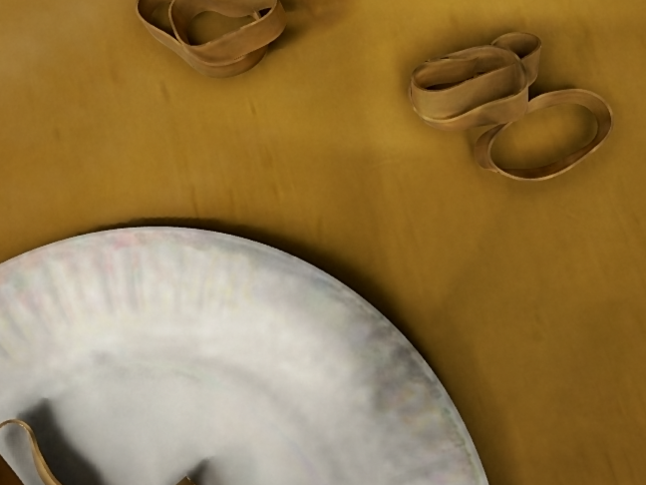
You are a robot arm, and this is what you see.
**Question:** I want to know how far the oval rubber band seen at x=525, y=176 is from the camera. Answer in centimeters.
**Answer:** Approximately 22.3 centimeters.

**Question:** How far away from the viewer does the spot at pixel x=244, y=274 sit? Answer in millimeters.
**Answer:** Approximately 214 millimeters.

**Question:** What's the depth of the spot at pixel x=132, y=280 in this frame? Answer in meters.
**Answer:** Approximately 0.217 meters.

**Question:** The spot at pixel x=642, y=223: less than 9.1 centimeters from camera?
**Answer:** Nope.

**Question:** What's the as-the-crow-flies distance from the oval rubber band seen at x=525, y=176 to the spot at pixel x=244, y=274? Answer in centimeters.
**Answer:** Approximately 10.6 centimeters.

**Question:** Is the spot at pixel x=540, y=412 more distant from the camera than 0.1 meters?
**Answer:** Yep.

